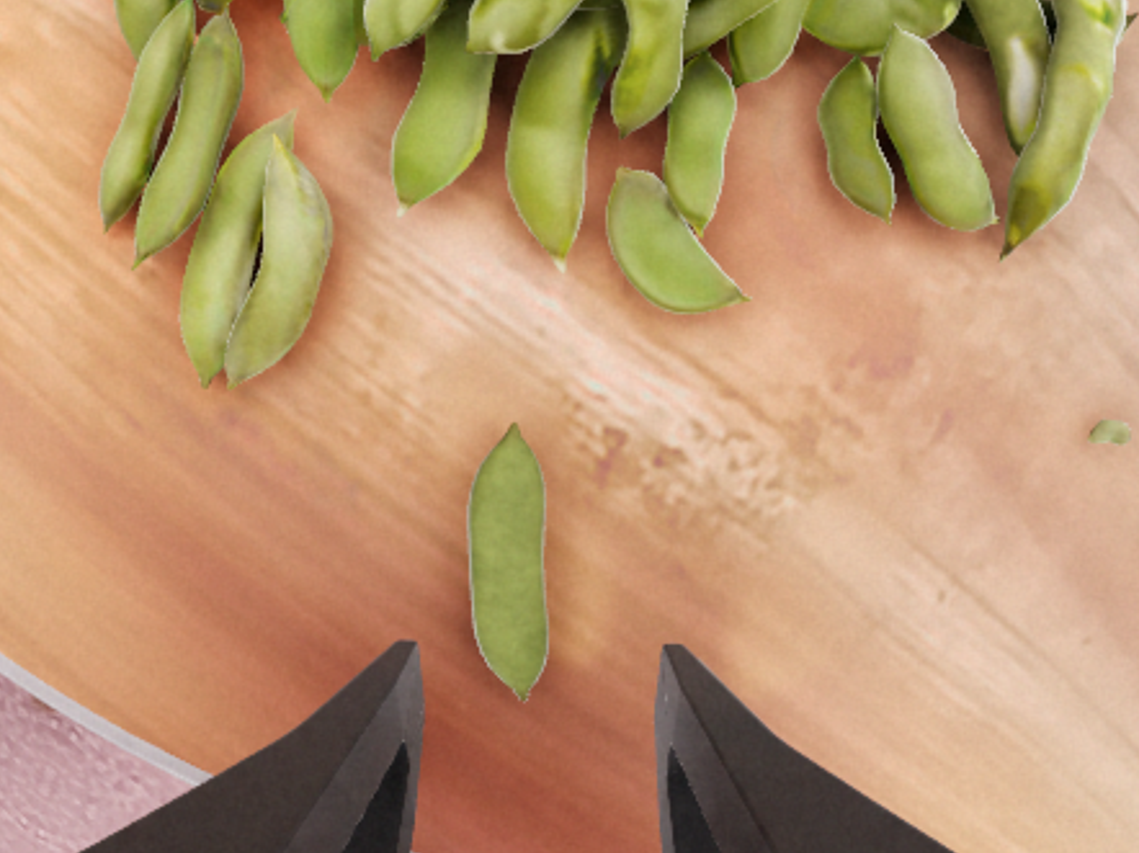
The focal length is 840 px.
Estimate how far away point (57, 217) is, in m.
0.136
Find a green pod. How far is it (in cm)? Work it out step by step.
Location: (501, 583)
Edge pixels: (504, 435), (509, 684)
Size in pixels = √((509 − 504)² + (684 − 435)²) = 249 px
Real size ≈ 4.5 cm
Distance from the camera = focal length × real size ÷ size in pixels = 840 × 4.5 ÷ 249 = 15.2 cm
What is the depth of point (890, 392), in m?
0.143
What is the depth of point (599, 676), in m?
0.154
